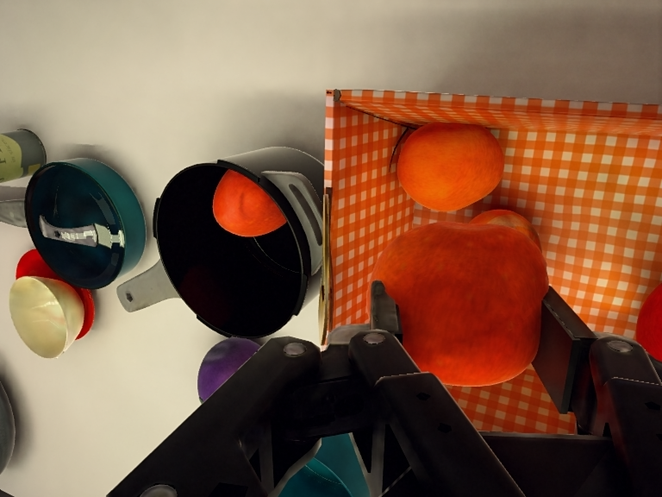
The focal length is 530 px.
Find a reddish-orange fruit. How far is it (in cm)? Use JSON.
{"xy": [496, 274], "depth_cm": 14.3}
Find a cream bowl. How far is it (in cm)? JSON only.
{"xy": [44, 320], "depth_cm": 53.0}
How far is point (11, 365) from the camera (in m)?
0.607
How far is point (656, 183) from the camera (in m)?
0.291
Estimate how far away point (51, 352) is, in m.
0.510
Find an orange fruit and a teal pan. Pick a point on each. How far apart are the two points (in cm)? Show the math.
Orange fruit: at (449, 165), depth ≈ 28.3 cm
Teal pan: at (136, 244), depth ≈ 44.6 cm
Gap across the image ≈ 23.1 cm
Depth gap = 44.6 - 28.3 = 16.3 cm
Distance = √(gap across the image² + depth gap²) = √(23.1² + 16.3²) = 28.3 cm
